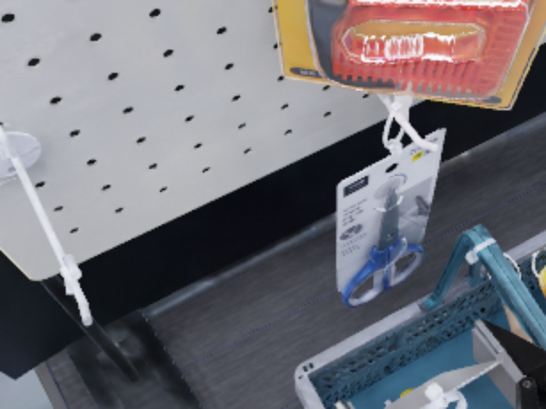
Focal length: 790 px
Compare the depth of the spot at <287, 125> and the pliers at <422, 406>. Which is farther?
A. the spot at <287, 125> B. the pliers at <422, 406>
A
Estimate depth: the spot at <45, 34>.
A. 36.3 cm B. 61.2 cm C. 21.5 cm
A
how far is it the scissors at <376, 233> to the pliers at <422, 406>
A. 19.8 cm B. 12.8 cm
A
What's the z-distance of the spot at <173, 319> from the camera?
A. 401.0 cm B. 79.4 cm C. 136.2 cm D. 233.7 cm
B
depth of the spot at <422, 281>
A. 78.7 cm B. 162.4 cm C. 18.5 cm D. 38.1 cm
A
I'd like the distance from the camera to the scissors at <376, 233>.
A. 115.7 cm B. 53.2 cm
B
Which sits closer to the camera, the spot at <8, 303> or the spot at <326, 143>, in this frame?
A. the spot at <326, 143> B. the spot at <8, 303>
A
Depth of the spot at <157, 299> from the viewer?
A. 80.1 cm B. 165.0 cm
A
